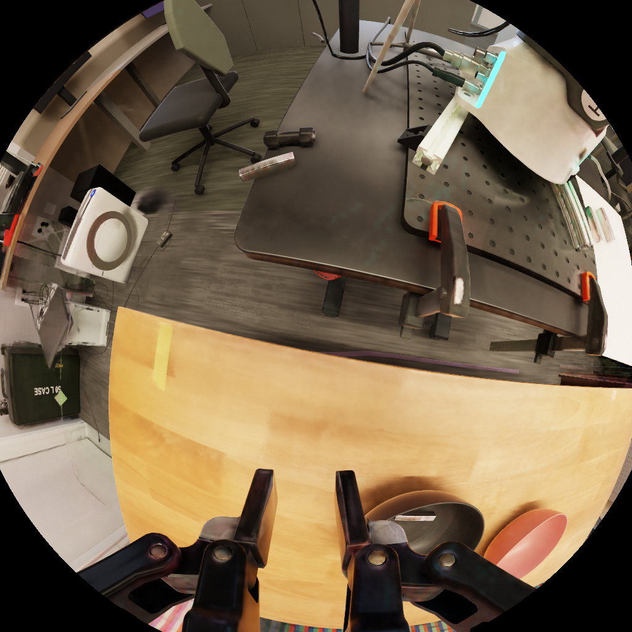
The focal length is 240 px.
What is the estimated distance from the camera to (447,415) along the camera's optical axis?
9.26 inches

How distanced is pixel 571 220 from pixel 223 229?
4.084 ft

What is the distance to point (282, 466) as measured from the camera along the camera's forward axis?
244 millimetres

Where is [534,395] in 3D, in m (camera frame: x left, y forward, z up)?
(-0.301, 0.224, -0.109)

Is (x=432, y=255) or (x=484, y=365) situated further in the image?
(x=484, y=365)

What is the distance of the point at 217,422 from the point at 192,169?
1.512 metres

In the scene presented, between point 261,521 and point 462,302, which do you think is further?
point 462,302

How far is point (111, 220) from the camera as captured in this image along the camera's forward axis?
0.860 metres

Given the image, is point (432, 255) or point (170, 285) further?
point (170, 285)

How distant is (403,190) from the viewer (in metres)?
0.203

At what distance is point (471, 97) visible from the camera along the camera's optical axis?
0.461ft

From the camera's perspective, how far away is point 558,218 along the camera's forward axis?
0.571 feet

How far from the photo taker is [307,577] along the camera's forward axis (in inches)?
8.54

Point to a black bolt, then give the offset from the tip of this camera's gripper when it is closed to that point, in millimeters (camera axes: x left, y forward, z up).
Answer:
(308,136), offset (4, 117, 254)

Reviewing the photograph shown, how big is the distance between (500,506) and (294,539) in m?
0.310

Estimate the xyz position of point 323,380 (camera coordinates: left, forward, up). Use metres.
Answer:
(-0.008, 0.252, -0.069)

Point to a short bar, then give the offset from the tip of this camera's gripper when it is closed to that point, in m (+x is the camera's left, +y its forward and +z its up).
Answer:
(266, 170), offset (0.045, 0.123, 0.216)

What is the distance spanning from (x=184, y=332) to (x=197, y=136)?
1.693 metres

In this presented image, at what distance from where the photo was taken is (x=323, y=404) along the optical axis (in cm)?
24.9
